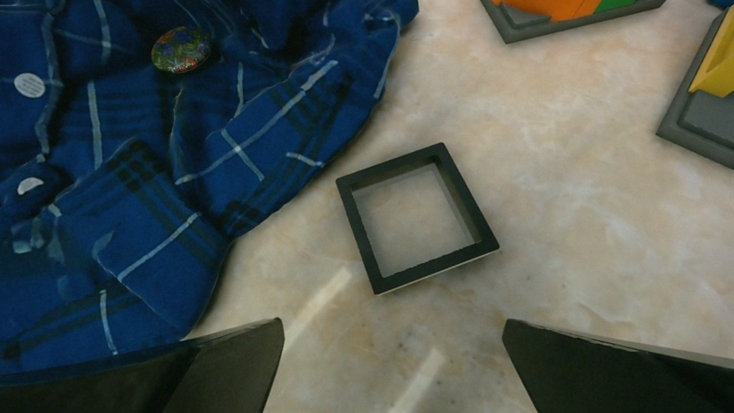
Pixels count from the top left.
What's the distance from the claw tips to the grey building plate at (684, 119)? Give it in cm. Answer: 21.6
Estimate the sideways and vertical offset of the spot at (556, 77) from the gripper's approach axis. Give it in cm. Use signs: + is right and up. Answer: [13.1, 8.3]
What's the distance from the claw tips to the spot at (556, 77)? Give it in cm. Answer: 21.2
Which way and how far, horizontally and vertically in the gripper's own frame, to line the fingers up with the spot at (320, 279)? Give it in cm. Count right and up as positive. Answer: [-3.8, -2.7]
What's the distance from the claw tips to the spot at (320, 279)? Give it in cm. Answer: 6.9
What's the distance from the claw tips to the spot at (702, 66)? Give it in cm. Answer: 26.3
